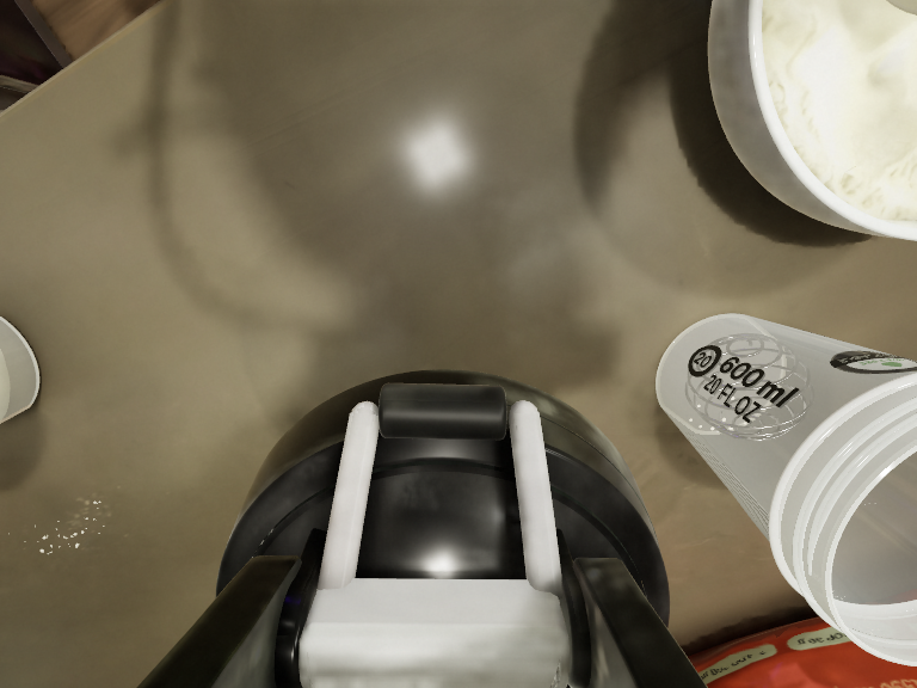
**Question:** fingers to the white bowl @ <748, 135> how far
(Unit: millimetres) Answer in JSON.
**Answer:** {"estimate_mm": 186}

